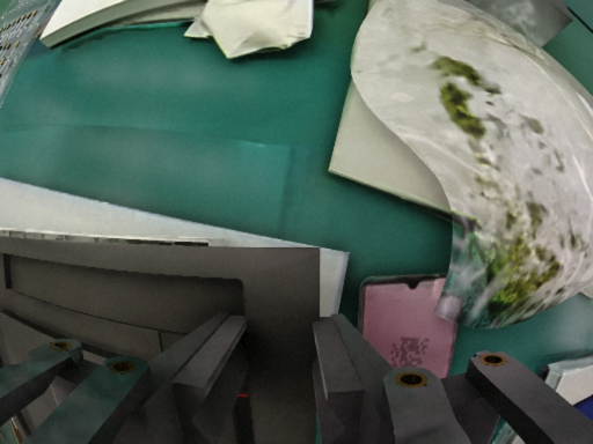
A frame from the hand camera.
Question: Is the point at 115,149 at less than 40 centimetres from the camera?
Answer: yes

Question: Please verify whether the lens is less than 8.7 centimetres from the point at 4,208.
Answer: no

Question: What distance separates the point at 315,116 from the camera?
Answer: 16 centimetres

Question: Estimate how far from the lens the point at 383,234 is.
Answer: 16 centimetres

Question: Give the depth of the point at 407,61 relative to the camera.
Answer: 14 centimetres

Question: Range to the plastic sheet at 414,67?
Answer: 14 centimetres

Question: Measure the point at 383,234 to the plastic sheet at 414,67, straight line.
Answer: 11 centimetres

Question: For this image, determine the depth of the point at 94,345.
Answer: 10 centimetres

